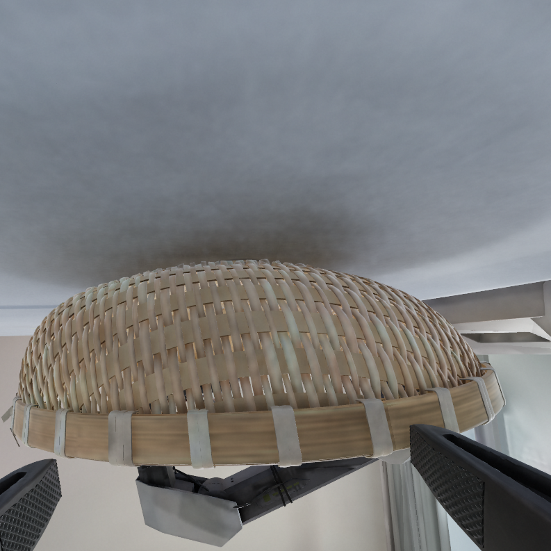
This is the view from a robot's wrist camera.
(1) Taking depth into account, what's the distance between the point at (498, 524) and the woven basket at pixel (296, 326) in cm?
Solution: Around 6.8 centimeters, point to point.
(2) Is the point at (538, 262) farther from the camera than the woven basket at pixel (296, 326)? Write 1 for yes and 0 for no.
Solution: 1
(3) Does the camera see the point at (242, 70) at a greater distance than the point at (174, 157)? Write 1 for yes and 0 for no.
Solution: 0
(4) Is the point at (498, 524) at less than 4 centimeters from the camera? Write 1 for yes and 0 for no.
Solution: 0
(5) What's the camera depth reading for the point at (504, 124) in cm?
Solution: Depth: 9.1 centimeters.
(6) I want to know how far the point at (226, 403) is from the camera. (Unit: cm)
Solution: Depth: 10.7 centimeters.
